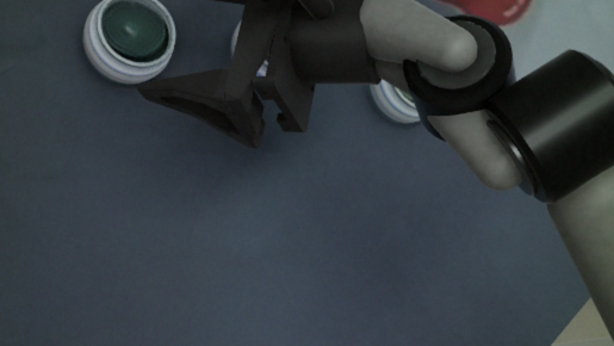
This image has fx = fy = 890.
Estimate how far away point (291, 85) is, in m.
0.518
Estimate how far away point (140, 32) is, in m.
0.627
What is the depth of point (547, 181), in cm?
43.8
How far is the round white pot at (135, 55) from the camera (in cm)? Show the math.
True size ≈ 6.6 cm
Edge pixels: (88, 58), (171, 16)
Size in the image = sqrt((171 - 88)^2 + (58 - 16)^2) = 93 px
Depth = focal length * true size / size in the image = 890 * 6.6 / 93 = 63.2 cm
